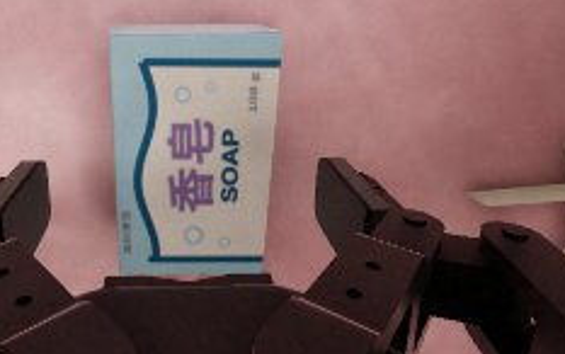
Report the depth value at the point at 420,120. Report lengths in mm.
Roughly 220 millimeters.
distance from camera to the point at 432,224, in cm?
Roughly 11.1 centimeters.
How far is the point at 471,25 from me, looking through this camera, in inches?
Roughly 8.1 inches.
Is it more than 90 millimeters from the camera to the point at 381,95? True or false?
True.
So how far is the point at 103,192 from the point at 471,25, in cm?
Roughly 17.9 centimeters.
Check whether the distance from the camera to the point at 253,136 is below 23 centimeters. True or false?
True.
